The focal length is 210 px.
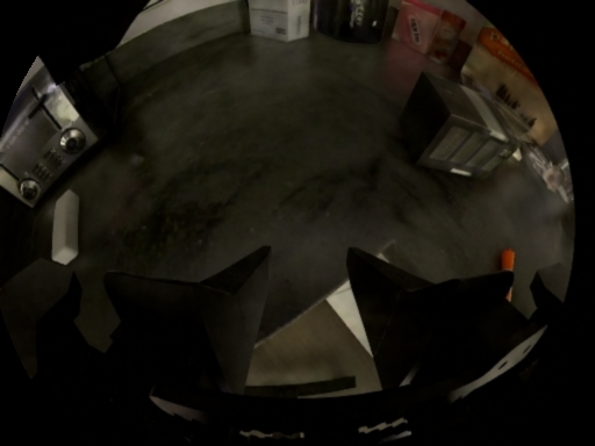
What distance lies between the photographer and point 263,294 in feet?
0.289

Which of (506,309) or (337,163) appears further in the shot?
(337,163)

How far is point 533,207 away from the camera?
212 mm

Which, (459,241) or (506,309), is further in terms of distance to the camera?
(459,241)

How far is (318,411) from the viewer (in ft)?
0.078

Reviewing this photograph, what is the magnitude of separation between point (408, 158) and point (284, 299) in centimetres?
21.0

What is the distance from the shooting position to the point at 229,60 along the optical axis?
12.63 inches

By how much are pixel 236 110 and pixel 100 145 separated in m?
0.255

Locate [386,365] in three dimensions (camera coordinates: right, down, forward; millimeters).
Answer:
(33, 52, 61)

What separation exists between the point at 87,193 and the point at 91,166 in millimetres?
58

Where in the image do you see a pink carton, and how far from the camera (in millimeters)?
(417, 13), 317 millimeters

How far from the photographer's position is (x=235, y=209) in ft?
0.630

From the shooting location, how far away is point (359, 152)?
0.735 ft

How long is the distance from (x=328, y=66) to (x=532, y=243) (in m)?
0.460

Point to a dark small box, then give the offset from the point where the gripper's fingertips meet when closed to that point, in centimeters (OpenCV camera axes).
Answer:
(447, 134), offset (14.6, -10.7, 5.4)

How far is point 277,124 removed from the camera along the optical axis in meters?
0.238

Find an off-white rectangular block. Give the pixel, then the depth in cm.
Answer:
(69, 224), 15.9 cm

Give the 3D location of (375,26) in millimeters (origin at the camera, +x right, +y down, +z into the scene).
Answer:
(184, -463, 324)

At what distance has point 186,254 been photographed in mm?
173
